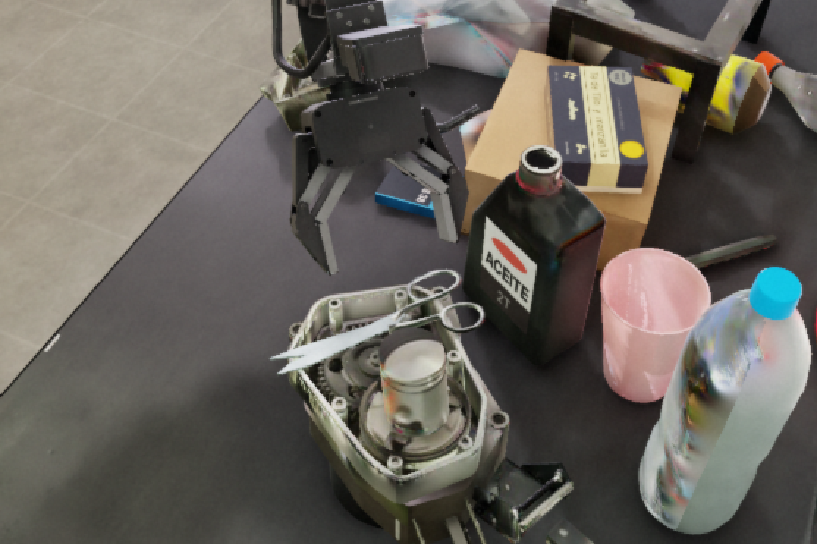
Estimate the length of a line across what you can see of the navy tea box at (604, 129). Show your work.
Physical size ≈ 9.7 cm
Edges: (547, 129), (642, 129)
Size in the image = 642 − 547 = 95 px
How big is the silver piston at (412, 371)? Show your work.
Physical size ≈ 8.0 cm
Edges: (409, 327), (418, 436)
Size in the image = √((418 − 409)² + (436 − 327)²) = 109 px
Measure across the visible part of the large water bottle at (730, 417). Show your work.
Physical size ≈ 8.4 cm
Edges: (667, 391), (777, 437)
Size in the image = √((777 − 667)² + (437 − 391)²) = 119 px
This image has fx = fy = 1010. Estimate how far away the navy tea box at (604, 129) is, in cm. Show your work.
Depth = focal length × physical size ÷ size in the image = 1010 × 9.7 ÷ 95 = 103.1 cm
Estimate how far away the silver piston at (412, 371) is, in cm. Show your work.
Depth = focal length × physical size ÷ size in the image = 1010 × 8.0 ÷ 109 = 74.1 cm
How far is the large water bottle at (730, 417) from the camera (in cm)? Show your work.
Depth = focal length × physical size ÷ size in the image = 1010 × 8.4 ÷ 119 = 71.3 cm
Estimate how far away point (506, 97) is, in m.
1.12
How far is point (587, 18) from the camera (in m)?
1.12
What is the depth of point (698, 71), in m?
1.10
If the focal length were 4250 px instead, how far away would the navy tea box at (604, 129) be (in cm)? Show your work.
Depth = focal length × physical size ÷ size in the image = 4250 × 9.7 ÷ 95 = 433.9 cm
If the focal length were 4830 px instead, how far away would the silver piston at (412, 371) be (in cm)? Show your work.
Depth = focal length × physical size ÷ size in the image = 4830 × 8.0 ÷ 109 = 354.5 cm
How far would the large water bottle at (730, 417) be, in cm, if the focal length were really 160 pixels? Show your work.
Depth = focal length × physical size ÷ size in the image = 160 × 8.4 ÷ 119 = 11.3 cm
